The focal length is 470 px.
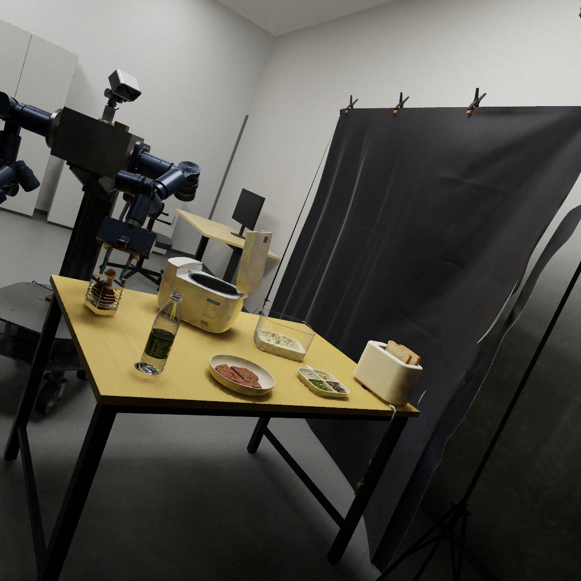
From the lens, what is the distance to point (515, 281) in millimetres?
1866

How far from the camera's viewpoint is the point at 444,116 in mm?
2541

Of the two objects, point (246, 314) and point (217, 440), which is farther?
point (217, 440)

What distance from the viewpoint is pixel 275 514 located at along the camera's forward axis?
206.4 centimetres

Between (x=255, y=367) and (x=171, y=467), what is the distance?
0.915 meters

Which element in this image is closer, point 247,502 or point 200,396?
point 200,396

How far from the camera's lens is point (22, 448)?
5.273ft

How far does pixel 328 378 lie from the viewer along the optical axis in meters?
1.690

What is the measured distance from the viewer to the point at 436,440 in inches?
75.09

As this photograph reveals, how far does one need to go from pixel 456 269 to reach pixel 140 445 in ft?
5.614

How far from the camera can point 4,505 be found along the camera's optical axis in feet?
5.154

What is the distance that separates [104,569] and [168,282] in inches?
37.18

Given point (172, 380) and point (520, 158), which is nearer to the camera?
point (172, 380)

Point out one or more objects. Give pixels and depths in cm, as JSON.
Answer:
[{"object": "white rice cooker", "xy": [203, 300], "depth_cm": 166.7}, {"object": "clear bottle", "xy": [158, 356], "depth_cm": 120.6}, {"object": "metal utensil holder", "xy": [110, 311], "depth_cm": 148.7}, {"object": "rice cooker inner pot", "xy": [217, 285], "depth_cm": 187.6}, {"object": "white divided dish", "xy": [335, 393], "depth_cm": 156.6}, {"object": "white round plate", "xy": [269, 382], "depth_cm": 143.6}]

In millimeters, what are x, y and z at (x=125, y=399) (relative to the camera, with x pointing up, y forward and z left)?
(-251, 1082, 379)

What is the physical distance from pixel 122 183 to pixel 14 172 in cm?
64.6

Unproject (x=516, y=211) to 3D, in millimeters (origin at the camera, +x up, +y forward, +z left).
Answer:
(334, 2000, -962)

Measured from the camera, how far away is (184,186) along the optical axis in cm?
199.7
